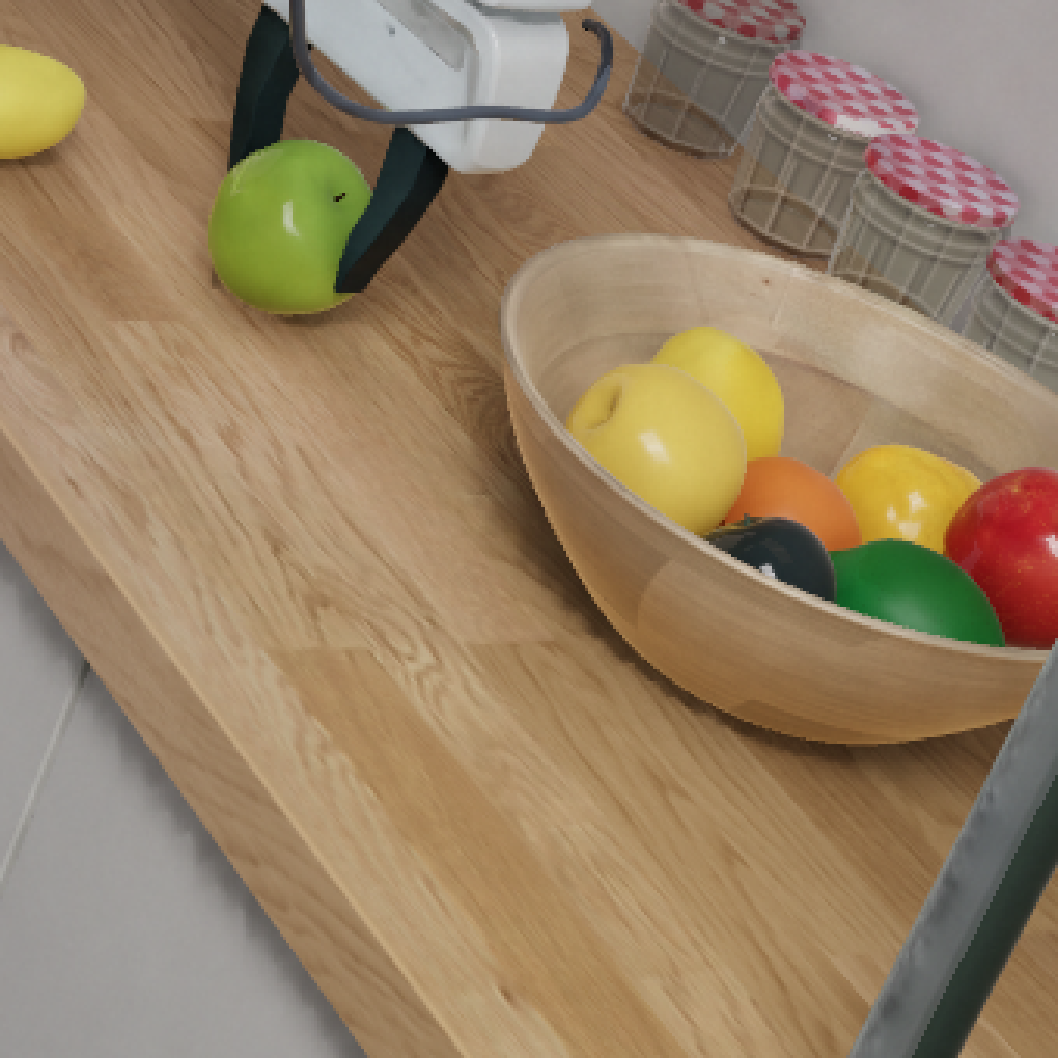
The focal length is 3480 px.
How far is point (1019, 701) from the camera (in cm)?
139.4
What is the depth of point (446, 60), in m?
1.55
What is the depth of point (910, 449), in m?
1.53
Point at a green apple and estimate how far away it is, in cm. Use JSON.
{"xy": [281, 216], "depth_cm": 160.3}
